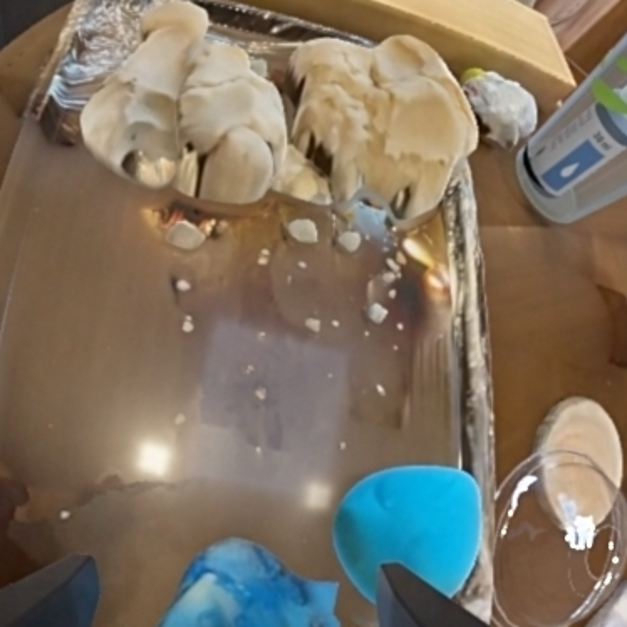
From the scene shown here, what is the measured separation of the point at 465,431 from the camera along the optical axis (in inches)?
8.19

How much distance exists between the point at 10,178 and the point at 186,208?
0.228 ft

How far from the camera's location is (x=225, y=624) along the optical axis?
0.457ft

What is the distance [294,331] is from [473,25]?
0.226m

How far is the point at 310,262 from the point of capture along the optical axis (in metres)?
0.207

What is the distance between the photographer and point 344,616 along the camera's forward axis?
168mm

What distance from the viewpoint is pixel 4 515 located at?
0.452 ft

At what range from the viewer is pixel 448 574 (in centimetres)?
14.7

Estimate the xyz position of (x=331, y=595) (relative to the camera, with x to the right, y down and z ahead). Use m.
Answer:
(0.006, 0.078, 0.129)

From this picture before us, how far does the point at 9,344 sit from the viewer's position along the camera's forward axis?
6.09 inches

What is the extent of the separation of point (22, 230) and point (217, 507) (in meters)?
0.121

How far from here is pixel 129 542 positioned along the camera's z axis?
0.151 m

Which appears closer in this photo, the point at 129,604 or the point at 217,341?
the point at 129,604

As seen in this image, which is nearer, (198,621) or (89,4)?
(198,621)

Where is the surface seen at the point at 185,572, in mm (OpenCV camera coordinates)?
(-41, 85, 152)

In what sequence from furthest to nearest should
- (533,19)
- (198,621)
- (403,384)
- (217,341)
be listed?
1. (533,19)
2. (403,384)
3. (217,341)
4. (198,621)

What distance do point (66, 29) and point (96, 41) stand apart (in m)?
0.017

